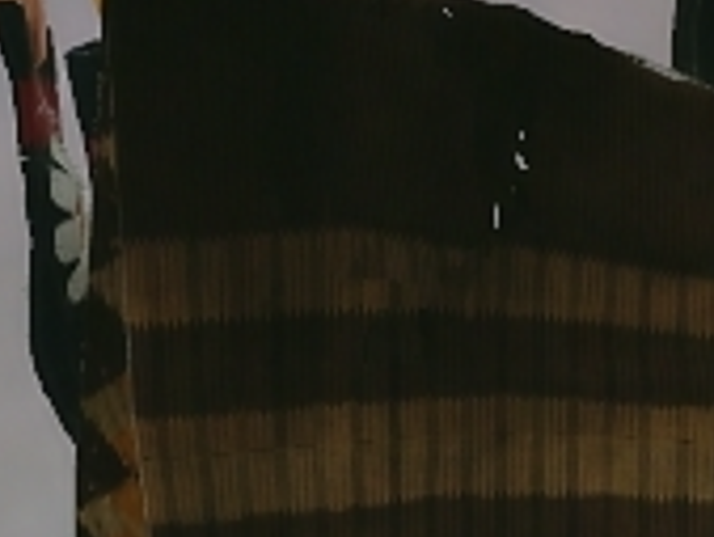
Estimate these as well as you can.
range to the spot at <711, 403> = 9.6 centimetres
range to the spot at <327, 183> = 9.7 centimetres
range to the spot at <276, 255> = 9.7 centimetres
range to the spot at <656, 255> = 9.2 centimetres
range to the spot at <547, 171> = 9.0 centimetres
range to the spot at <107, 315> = 20.8 centimetres
